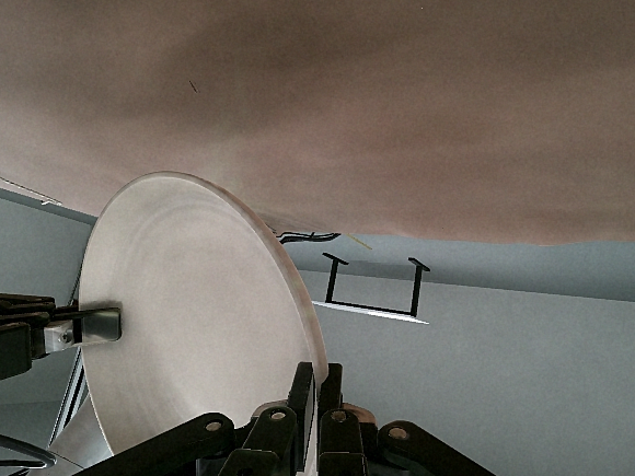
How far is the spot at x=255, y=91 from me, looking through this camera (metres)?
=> 0.343 metres
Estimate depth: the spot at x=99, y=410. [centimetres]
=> 24.2 centimetres
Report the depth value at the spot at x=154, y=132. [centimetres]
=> 48.1 centimetres
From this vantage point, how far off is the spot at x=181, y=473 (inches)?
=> 4.2 inches
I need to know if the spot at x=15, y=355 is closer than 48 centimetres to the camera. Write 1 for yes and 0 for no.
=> 1
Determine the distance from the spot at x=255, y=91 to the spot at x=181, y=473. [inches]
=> 12.4 inches
